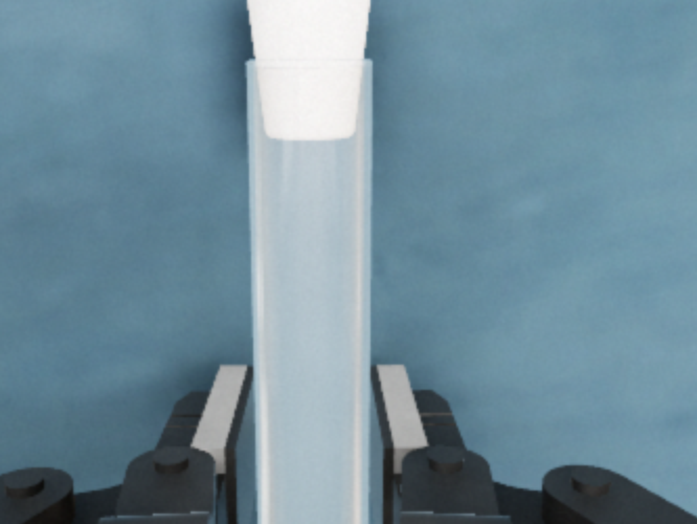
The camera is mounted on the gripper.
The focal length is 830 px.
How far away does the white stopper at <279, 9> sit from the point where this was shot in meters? 0.13 m
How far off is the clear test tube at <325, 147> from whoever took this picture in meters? 0.13 m
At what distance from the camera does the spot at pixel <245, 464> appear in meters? 0.14 m
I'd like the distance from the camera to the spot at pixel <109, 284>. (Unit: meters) 0.16 m
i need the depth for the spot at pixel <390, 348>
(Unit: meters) 0.16 m
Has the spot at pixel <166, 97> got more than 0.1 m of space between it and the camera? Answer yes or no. Yes
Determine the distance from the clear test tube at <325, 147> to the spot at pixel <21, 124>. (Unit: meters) 0.06 m
